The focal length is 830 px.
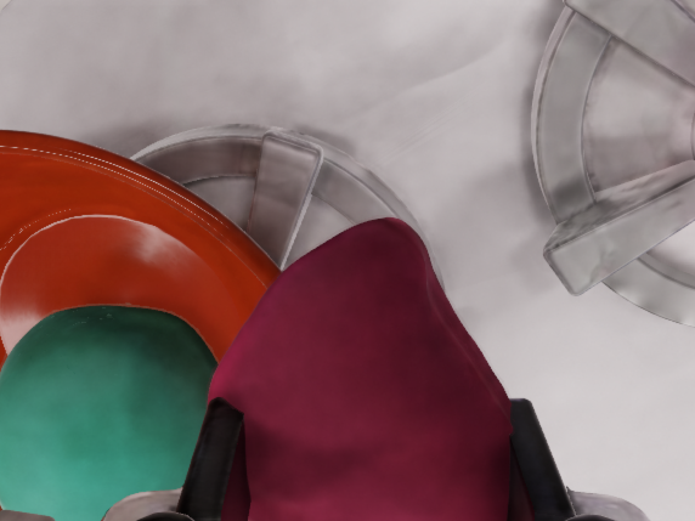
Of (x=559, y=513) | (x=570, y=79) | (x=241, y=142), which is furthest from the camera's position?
(x=241, y=142)

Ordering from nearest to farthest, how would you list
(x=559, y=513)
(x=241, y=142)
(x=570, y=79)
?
(x=559, y=513) → (x=570, y=79) → (x=241, y=142)

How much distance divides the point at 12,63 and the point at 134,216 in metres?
0.07

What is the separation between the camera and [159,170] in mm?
256

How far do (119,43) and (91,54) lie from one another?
0.01 meters

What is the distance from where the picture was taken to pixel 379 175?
0.26m

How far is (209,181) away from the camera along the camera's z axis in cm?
26.4

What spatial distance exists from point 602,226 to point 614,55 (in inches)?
1.88

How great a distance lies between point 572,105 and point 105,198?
135mm

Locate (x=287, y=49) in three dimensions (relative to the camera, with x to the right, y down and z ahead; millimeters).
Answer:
(-18, -63, 247)

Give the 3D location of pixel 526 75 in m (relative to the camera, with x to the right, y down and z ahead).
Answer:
(0.052, -0.053, 0.241)

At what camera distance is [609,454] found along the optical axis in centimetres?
28.9

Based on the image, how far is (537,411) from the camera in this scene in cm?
28.6

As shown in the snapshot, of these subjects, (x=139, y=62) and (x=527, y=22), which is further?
(x=139, y=62)

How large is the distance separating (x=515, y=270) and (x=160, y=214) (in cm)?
11.2

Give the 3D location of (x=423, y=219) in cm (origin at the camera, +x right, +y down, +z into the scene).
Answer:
(2.4, -1.3, 26.3)

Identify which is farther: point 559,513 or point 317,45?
point 317,45

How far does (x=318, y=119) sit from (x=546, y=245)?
78mm

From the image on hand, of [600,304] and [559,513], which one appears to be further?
[600,304]

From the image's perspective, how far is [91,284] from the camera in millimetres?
258

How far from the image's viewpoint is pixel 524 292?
0.882 ft

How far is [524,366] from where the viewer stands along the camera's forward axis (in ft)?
0.92

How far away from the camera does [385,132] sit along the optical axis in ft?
0.83
